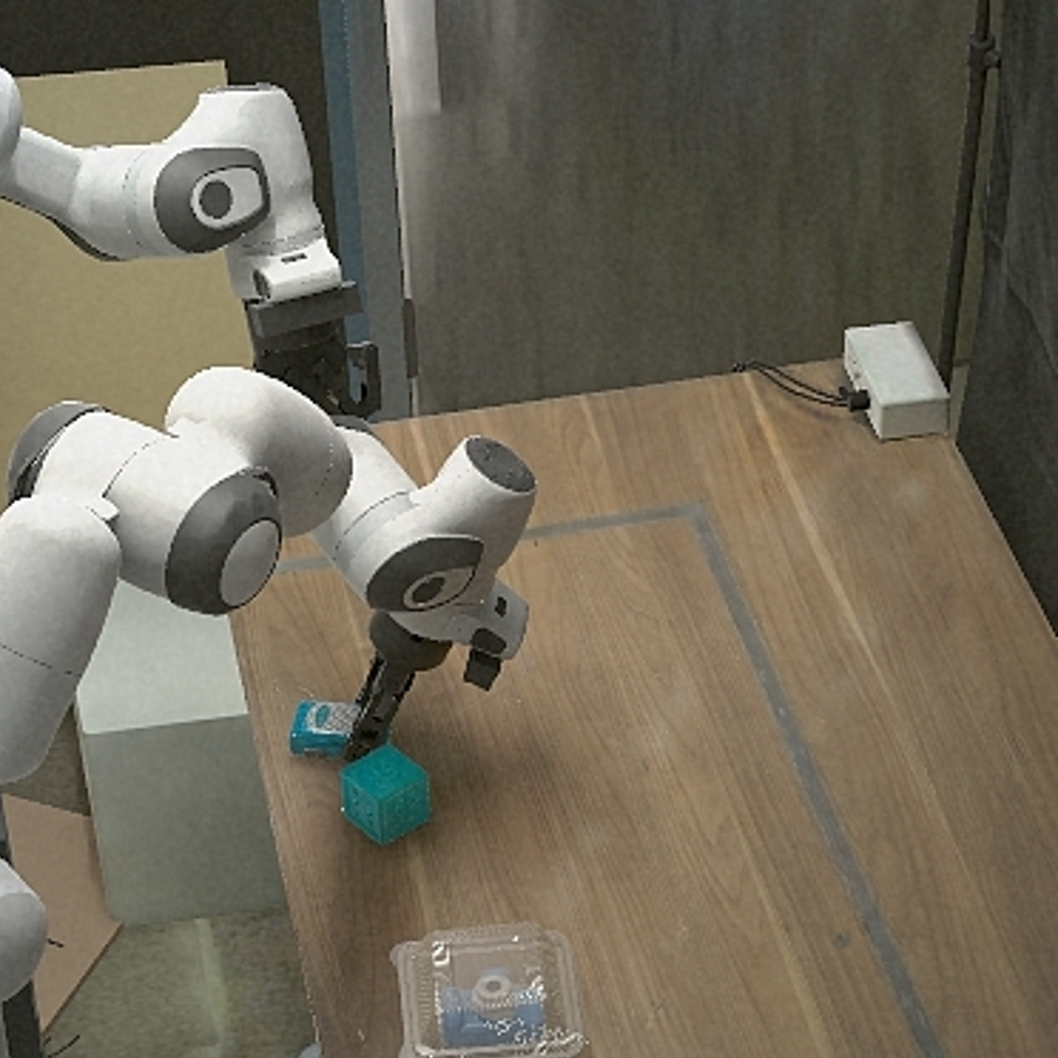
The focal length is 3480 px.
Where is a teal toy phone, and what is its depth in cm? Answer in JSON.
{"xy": [325, 735], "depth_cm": 309.9}
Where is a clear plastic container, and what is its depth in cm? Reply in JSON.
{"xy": [499, 1005], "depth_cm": 275.3}
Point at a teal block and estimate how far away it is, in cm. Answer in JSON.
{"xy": [402, 789], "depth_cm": 299.9}
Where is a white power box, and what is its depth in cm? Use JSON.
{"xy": [900, 388], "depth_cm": 343.4}
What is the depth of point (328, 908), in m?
2.961
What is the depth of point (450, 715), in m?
3.154
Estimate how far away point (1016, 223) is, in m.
3.501
